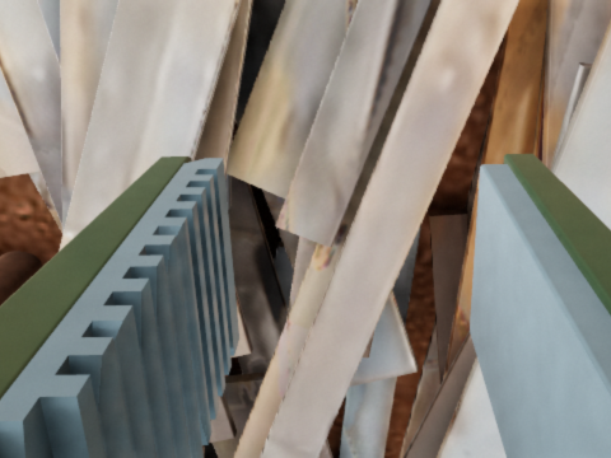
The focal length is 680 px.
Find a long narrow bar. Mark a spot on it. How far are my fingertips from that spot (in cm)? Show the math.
Where the fingertips would meet: at (349, 252), depth: about 8.2 cm
Long narrow bar: at (420, 168), depth: about 20.6 cm
Ahead = object depth - fingertip depth = 20.6 - 8.2 = 12.4 cm
Right of the fingertips: about 1.8 cm
Down from the fingertips: about -2.1 cm
Straight-line distance = sqrt(ahead^2 + right^2 + down^2) = sqrt(12.4^2 + 1.8^2 + (-2.1)^2) = 12.7 cm
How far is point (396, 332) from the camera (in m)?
0.258
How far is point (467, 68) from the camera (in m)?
0.194
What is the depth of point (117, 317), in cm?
4.4
